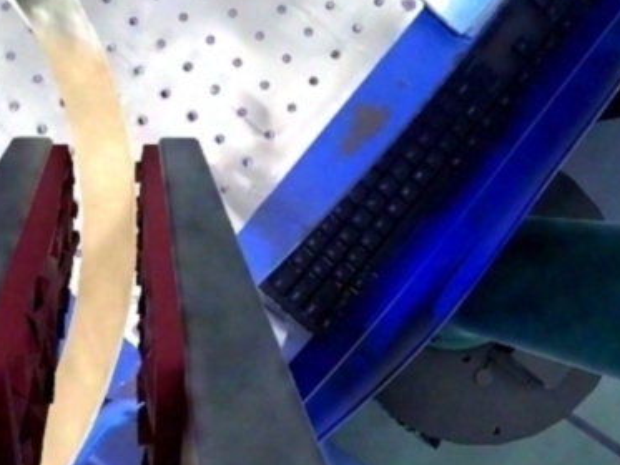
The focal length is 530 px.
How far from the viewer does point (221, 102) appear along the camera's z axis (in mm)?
348

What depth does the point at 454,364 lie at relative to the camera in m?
0.947

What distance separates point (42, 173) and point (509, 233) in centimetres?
50.3

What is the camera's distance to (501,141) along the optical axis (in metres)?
0.523

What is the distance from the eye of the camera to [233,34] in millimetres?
348

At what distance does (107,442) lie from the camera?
0.658 meters

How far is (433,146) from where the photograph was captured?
0.514m

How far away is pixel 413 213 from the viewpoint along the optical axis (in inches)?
19.89

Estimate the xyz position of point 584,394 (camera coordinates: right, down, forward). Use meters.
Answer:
(0.385, 0.244, 1.021)

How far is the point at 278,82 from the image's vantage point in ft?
1.183

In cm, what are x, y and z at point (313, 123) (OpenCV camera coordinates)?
(-0.6, -7.6, 37.0)

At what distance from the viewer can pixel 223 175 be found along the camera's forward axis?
35.1cm

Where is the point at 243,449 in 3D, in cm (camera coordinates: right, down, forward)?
(-0.4, 1.2, 2.9)
